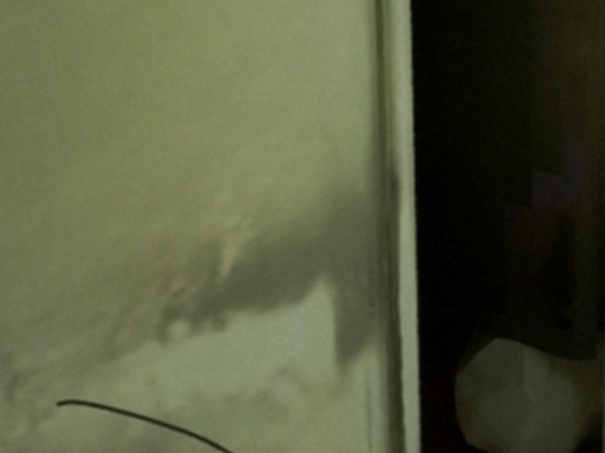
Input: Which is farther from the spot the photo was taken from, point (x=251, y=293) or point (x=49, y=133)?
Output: Point (x=251, y=293)
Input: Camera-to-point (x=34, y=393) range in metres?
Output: Around 2.06 m
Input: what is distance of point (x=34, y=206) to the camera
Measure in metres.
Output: Around 1.99 m
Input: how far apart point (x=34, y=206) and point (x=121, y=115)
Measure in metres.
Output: Around 0.15 m
